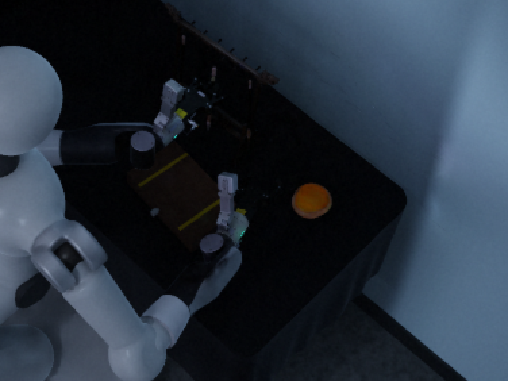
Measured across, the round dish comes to 0.09 m.
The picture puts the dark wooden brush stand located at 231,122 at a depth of 2.62 m.
